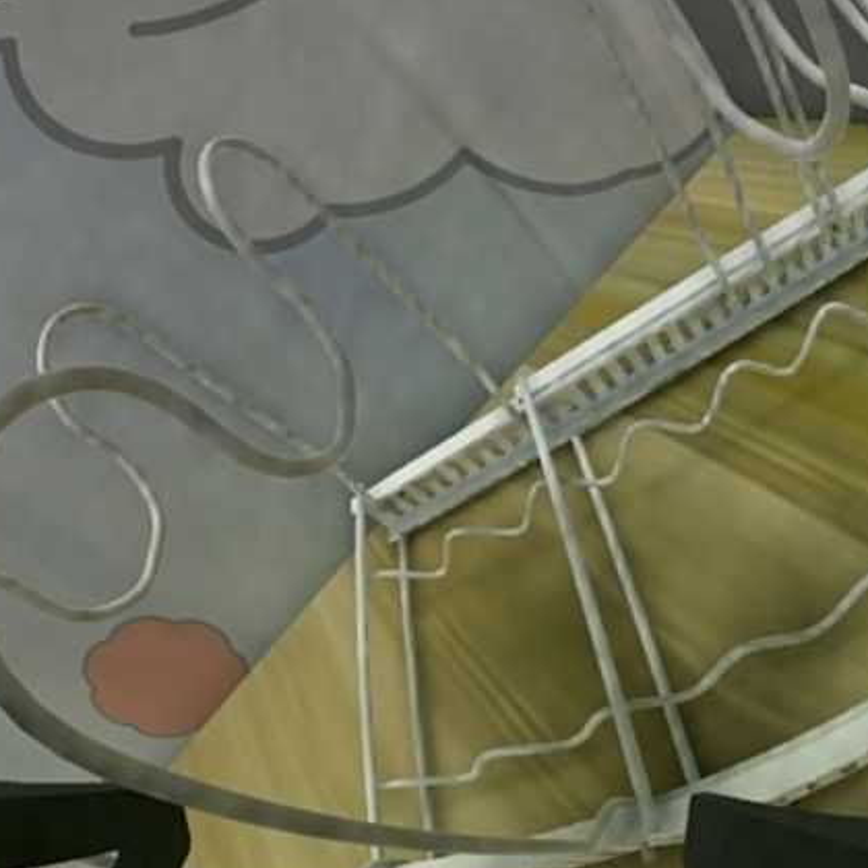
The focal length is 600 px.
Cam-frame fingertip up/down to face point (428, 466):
Up
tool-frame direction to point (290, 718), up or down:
Down
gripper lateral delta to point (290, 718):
3.6 inches left
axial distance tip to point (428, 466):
6.9 inches
